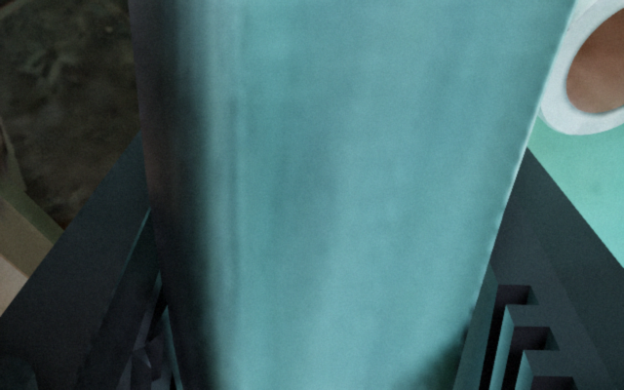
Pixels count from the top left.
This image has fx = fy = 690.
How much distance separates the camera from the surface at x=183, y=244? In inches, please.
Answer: I'd estimate 1.3 inches.
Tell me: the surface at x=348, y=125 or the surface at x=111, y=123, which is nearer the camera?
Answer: The surface at x=348, y=125 is closer.
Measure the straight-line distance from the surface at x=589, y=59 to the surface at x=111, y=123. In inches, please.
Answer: It's about 8.6 inches.
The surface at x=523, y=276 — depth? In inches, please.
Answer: I'd estimate 1.7 inches.
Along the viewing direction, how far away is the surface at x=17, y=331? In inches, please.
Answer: It's about 1.5 inches away.
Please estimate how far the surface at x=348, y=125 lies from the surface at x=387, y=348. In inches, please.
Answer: I get 0.7 inches.
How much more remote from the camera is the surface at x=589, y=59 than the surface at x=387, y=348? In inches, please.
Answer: Estimated 9.5 inches.
